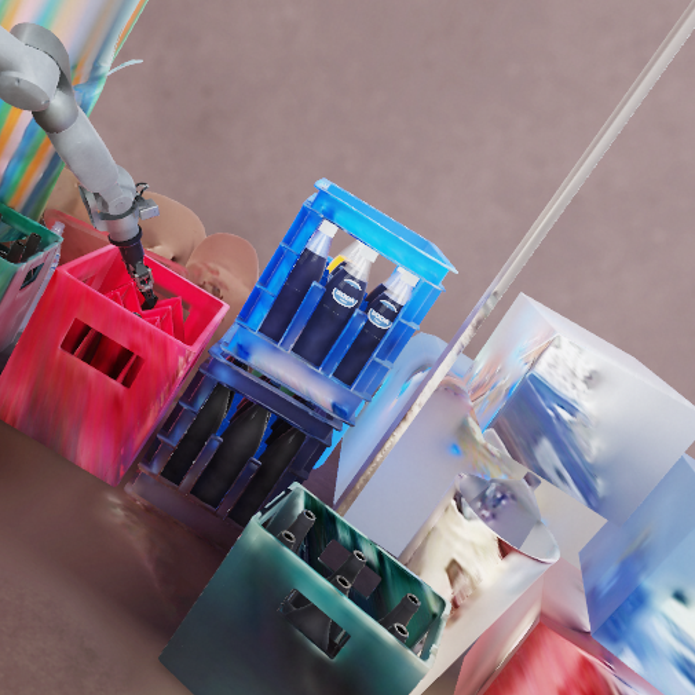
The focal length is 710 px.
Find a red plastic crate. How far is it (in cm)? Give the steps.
Location: (101, 358)
Edges: (33, 313), (174, 397)
Span in pixels = sqrt((174 - 33)^2 + (397 - 313)^2) = 164 px
Real span ≈ 32.0 cm
Distance from the camera = focal length * real span / span in pixels = 710 * 32.0 / 164 = 138.5 cm
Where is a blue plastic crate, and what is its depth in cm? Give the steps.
Location: (435, 267)
Edges: (269, 261), (406, 344)
Span in pixels = sqrt((406 - 269)^2 + (344 - 261)^2) = 160 px
Real span ≈ 30.8 cm
Distance from the camera = focal length * real span / span in pixels = 710 * 30.8 / 160 = 136.7 cm
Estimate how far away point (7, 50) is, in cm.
101.2
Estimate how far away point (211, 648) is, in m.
1.074
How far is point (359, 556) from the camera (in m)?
1.143
